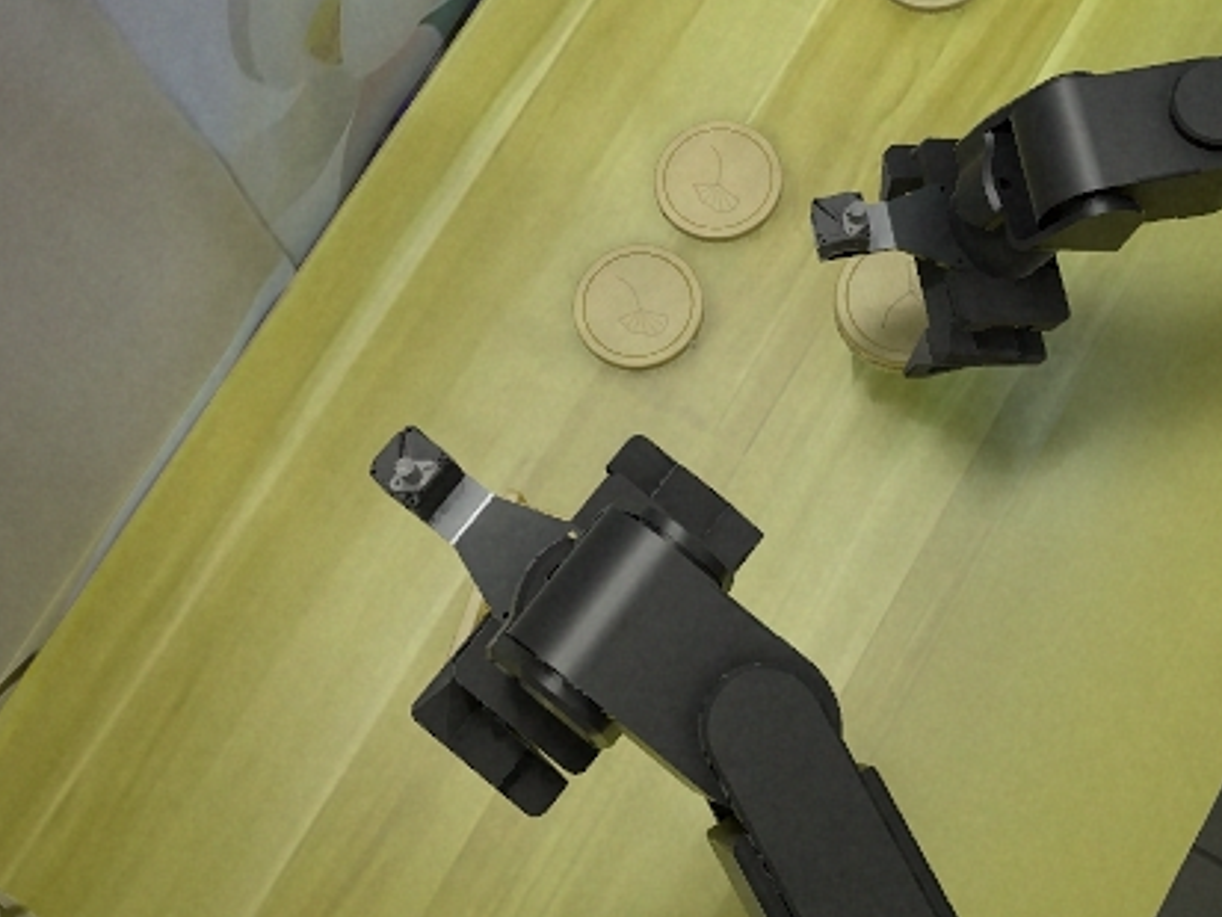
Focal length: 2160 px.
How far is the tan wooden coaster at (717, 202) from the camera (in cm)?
127.9
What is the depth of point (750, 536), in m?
0.868
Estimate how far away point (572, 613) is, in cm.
73.5
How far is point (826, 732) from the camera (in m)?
0.720
